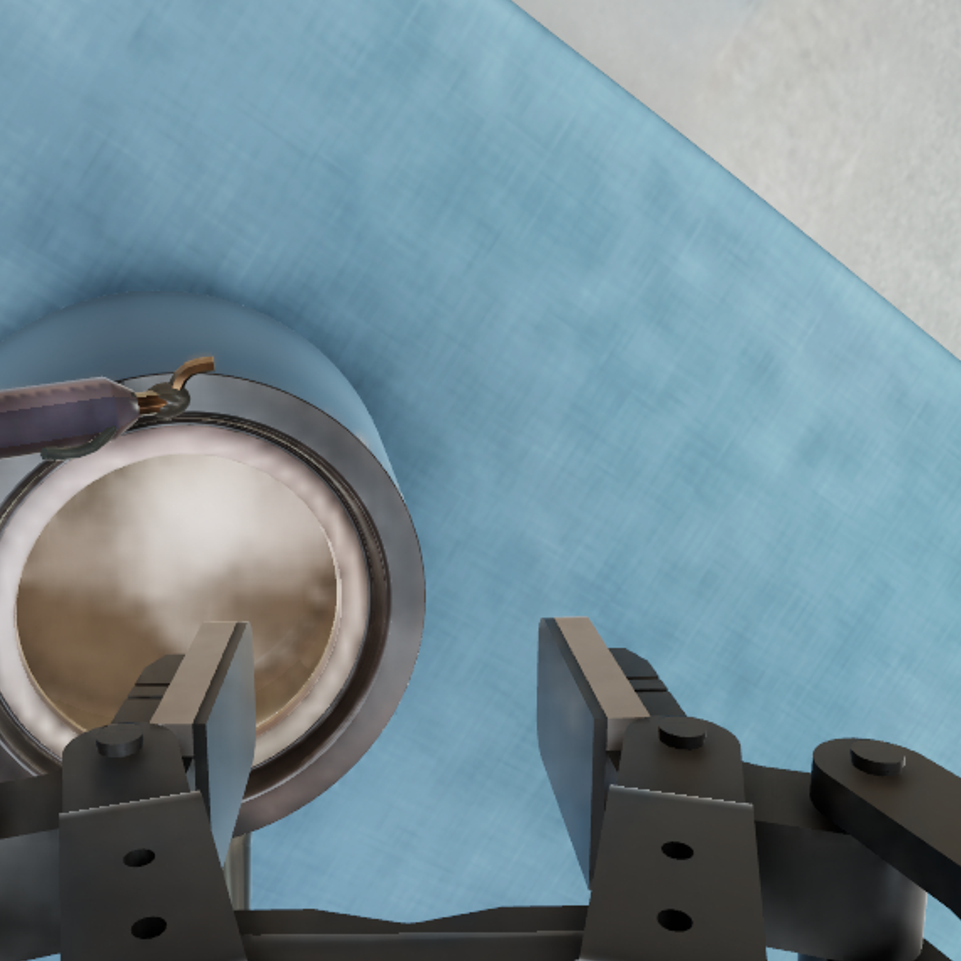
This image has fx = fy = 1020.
end effector centering move for point (904, 381) = 12.9 cm right and 3.3 cm up.
Image up/down needed from the tool axis for point (406, 520) = Up.
required lateral move for point (477, 626) = Right.
fingertips to point (904, 381) along approach axis = 11.3 cm.
